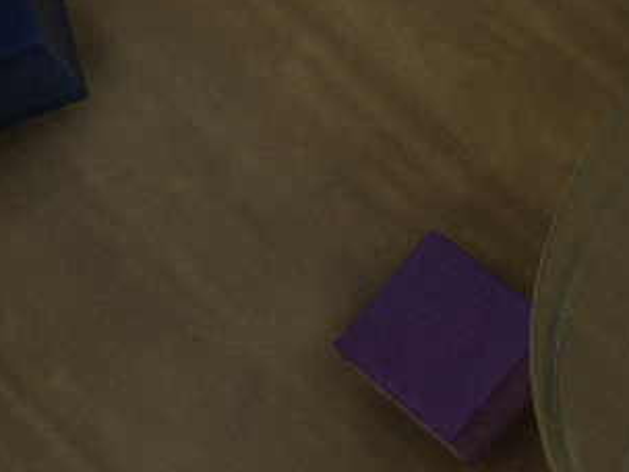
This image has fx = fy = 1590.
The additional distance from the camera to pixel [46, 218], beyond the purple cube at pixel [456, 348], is 53 mm.
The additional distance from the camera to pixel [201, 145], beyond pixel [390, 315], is 46 mm.
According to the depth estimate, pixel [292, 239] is 291 mm from the camera.
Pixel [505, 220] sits 283 mm from the camera.
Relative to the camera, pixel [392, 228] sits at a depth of 288 mm.
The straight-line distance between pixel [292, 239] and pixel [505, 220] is 39 mm.
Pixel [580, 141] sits 284 mm from the camera.
